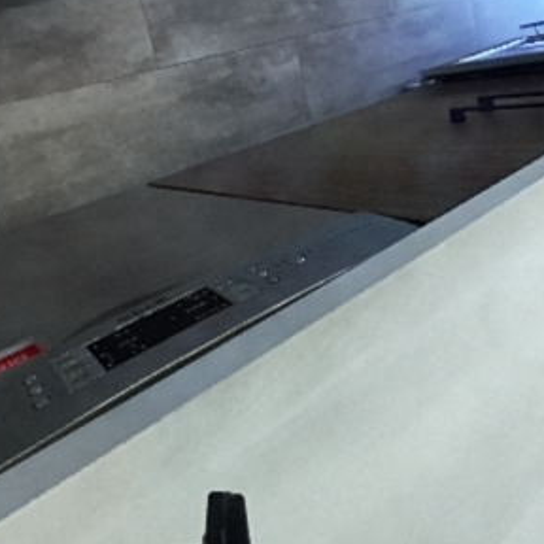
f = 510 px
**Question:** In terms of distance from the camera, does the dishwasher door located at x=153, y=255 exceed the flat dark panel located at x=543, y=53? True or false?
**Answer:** false

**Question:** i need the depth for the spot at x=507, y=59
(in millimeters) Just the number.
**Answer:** 1437

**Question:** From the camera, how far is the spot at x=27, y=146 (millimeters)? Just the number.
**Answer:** 1009

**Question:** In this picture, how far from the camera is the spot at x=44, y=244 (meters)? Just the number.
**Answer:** 0.798

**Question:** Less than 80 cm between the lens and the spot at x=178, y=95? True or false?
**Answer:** false

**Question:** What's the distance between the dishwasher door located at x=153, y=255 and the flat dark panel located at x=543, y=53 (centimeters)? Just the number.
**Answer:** 126.5

